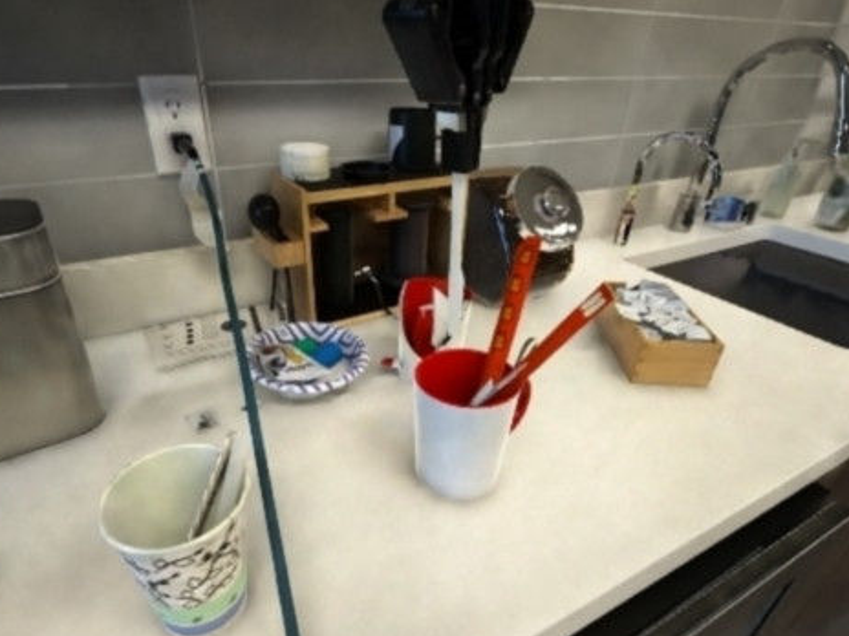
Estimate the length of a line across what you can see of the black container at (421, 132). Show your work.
Actual size: about 6.5 cm
Edges: (388, 140), (435, 140)
Size in pixels = 435 - 388 = 47 px
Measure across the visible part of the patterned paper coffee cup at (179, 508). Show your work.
Actual size: about 12.7 cm
Edges: (143, 456), (245, 602)
Size in pixels = sqrt((245 - 143)^2 + (602 - 456)^2) = 178 px
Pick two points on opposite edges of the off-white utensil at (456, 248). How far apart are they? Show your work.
Actual size: about 12.3 cm
Edges: (455, 334), (458, 173)
Size in pixels = sqrt((458 - 455)^2 + (334 - 173)^2) = 161 px
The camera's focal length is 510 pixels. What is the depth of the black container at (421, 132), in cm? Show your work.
Depth = focal length * actual size / size in pixels = 510 * 6.5 / 47 = 70.5 cm
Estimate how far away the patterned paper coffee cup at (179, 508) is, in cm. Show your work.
Depth = focal length * actual size / size in pixels = 510 * 12.7 / 178 = 36.4 cm
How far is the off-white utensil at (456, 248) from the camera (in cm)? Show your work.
Depth = focal length * actual size / size in pixels = 510 * 12.3 / 161 = 39.0 cm
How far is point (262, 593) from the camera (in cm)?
38.2
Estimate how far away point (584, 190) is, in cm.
105.0
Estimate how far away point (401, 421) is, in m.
0.56
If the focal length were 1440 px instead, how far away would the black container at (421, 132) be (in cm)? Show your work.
Depth = focal length * actual size / size in pixels = 1440 * 6.5 / 47 = 199.1 cm
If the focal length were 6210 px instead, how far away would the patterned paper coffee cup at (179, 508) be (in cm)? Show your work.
Depth = focal length * actual size / size in pixels = 6210 * 12.7 / 178 = 443.1 cm
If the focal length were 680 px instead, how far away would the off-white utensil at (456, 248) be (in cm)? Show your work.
Depth = focal length * actual size / size in pixels = 680 * 12.3 / 161 = 52.0 cm
